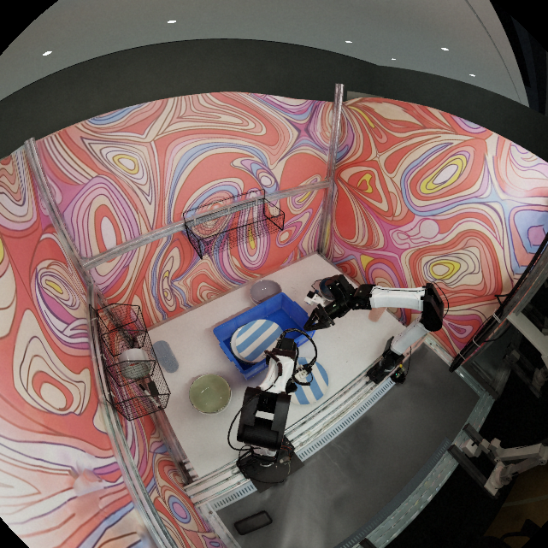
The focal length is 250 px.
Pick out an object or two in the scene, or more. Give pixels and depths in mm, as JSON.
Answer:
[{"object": "light green bowl", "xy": [203, 388], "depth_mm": 844}]

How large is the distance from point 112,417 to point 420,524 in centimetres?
183.5

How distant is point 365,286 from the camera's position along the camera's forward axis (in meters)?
0.787

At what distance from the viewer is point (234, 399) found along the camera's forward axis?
2.733 feet

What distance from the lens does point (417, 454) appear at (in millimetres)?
633

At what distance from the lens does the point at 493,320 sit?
678 millimetres

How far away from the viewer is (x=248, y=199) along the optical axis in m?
1.015

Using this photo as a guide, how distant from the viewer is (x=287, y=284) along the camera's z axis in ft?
4.210

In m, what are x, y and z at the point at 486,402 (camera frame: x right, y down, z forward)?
(0.989, 0.579, 0.735)

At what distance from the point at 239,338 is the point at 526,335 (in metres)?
1.178

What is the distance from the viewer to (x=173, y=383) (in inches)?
34.15

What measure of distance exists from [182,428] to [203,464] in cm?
15.6

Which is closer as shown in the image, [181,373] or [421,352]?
[181,373]

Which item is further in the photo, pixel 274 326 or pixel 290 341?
pixel 274 326

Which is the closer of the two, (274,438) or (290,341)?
(274,438)

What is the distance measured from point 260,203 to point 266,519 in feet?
3.893

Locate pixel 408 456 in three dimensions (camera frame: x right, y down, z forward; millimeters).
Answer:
(493, 661, 633)

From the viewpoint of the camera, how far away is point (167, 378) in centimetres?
88.2
